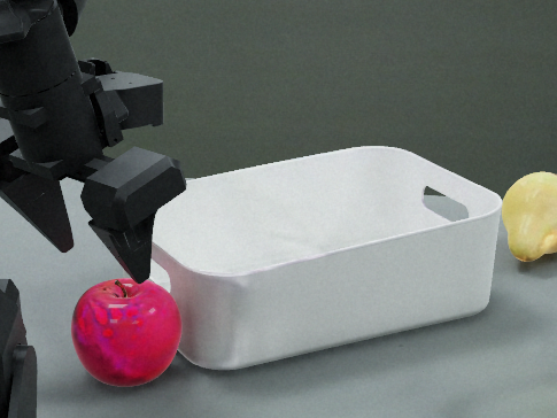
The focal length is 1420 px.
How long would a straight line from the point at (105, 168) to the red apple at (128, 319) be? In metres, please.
~0.134 meters
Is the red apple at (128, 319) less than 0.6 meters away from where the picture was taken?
No
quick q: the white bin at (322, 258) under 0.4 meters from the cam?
No
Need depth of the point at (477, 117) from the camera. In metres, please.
~2.128 meters
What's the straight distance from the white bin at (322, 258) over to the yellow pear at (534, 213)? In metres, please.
~0.276 meters
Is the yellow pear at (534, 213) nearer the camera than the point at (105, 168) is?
No
